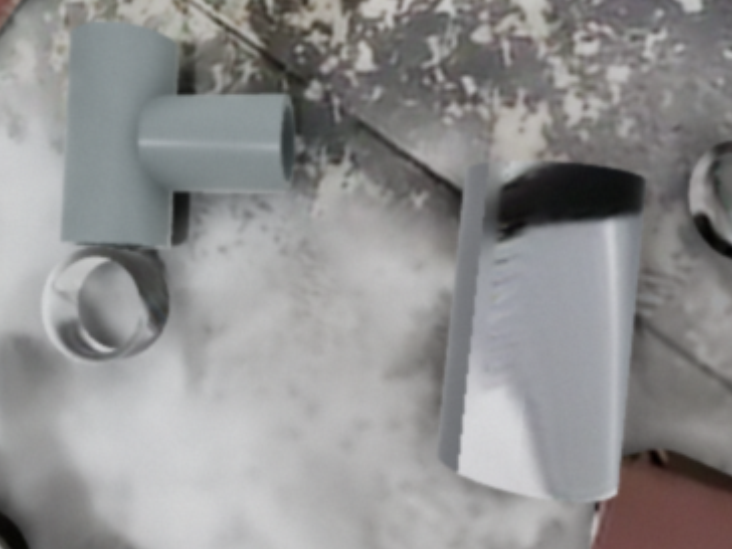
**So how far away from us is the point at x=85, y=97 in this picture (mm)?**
118mm.

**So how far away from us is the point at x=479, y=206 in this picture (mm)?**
112mm.

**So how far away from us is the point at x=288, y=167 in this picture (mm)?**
137mm.

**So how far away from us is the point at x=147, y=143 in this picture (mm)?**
119mm.

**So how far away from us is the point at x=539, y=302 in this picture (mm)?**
104mm.

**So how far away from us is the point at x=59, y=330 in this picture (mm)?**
133mm.

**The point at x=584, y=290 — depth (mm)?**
104mm.

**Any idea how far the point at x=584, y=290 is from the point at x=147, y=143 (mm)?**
90mm.

